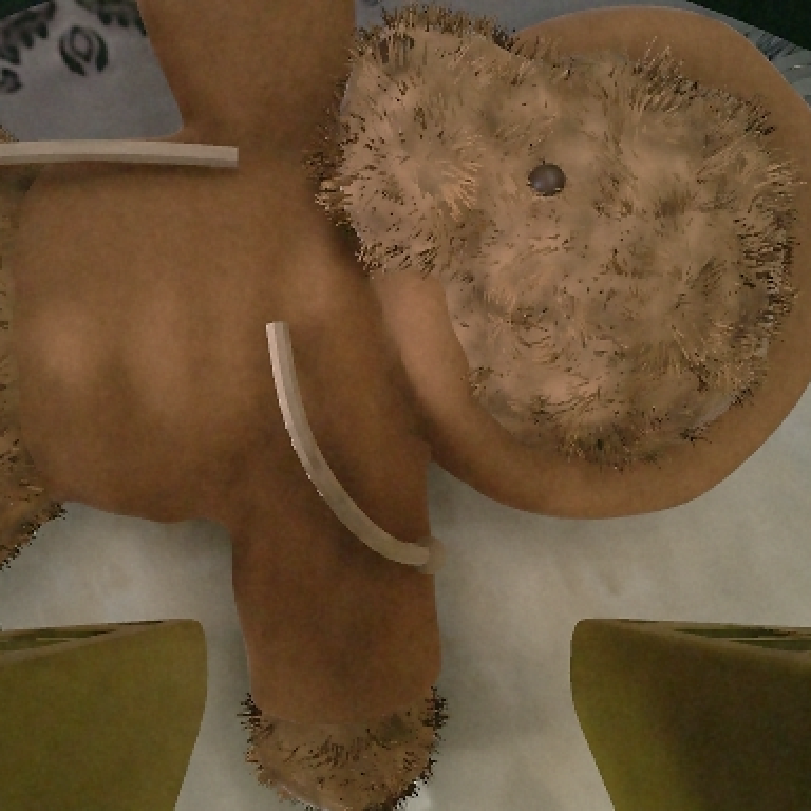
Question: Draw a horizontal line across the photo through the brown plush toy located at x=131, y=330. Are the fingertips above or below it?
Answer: Below

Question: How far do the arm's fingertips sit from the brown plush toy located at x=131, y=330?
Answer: About 7.5 centimeters

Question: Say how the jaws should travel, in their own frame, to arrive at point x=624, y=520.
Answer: Right: 7.2 centimeters; up: 0.3 centimeters; forward: 8.2 centimeters

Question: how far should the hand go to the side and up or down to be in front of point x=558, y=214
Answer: Right: 2.7 centimeters; up: 7.4 centimeters

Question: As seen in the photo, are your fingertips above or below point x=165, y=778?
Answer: Above

